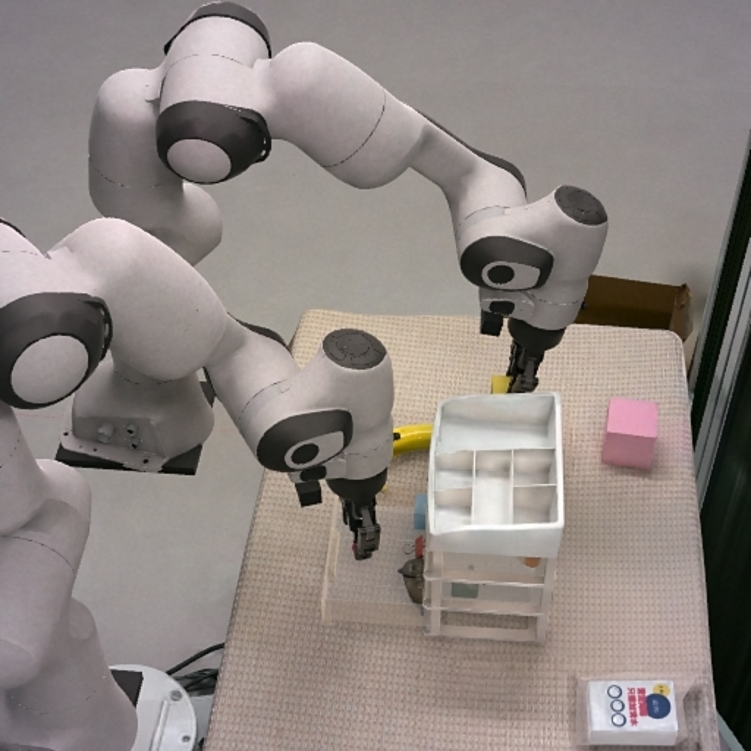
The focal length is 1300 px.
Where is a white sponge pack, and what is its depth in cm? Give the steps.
Position in the image: (660, 710)
Endpoints: (575, 707), (683, 709)
Size in pixels = √((683 - 575)² + (709 - 707)²) = 108 px
Physical size ≈ 12.7 cm
Distance = focal length · physical size / size in pixels = 1300 · 12.7 / 108 = 152.9 cm
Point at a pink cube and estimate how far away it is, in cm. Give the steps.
Position in the image: (635, 429)
Endpoints: (626, 466), (634, 399)
Size in pixels = √((634 - 626)² + (466 - 399)²) = 67 px
Physical size ≈ 9.6 cm
Distance = focal length · physical size / size in pixels = 1300 · 9.6 / 67 = 186.3 cm
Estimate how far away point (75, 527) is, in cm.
132.9
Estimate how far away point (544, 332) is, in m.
1.66
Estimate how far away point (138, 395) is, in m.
1.79
